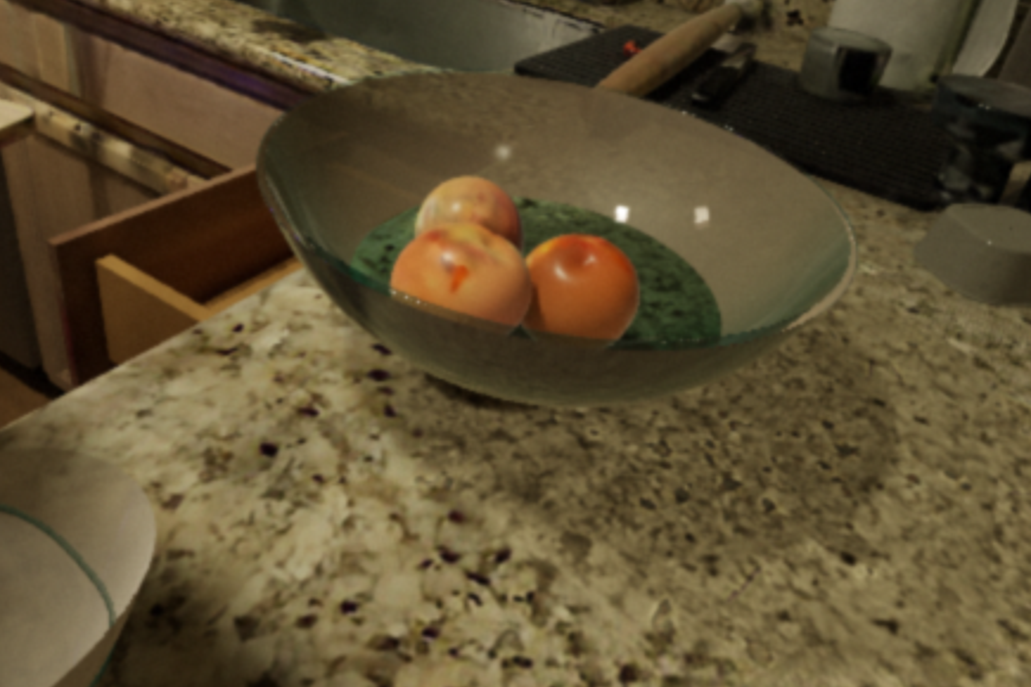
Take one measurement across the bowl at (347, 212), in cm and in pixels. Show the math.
Physical span ≈ 26.1 cm
Edges: (258, 183), (838, 299)
Span in pixels = √((838 − 258)² + (299 − 183)²) = 591 px
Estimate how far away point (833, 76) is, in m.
0.847
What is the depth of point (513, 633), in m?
0.292
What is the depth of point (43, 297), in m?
1.361
